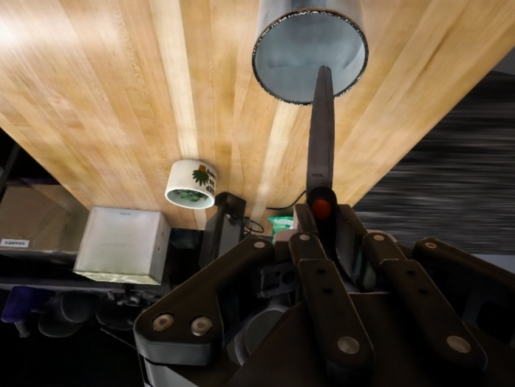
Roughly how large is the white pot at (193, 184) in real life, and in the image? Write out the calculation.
Actual span ≈ 7.6 cm
Edge pixels: (169, 178), (215, 189)
Span in the image = √((215 - 169)² + (189 - 178)²) = 47 px
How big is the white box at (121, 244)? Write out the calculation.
Actual span ≈ 17.8 cm
Edge pixels: (119, 282), (124, 208)
Span in the image = √((124 - 119)² + (282 - 208)²) = 74 px
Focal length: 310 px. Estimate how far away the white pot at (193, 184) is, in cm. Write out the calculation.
Depth = focal length × actual span / span in the image = 310 × 7.6 / 47 = 50.1 cm
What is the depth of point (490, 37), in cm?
28.1
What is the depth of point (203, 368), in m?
0.077
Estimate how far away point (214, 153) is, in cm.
48.2
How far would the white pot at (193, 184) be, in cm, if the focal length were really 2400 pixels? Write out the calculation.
Depth = focal length × actual span / span in the image = 2400 × 7.6 / 47 = 388.1 cm
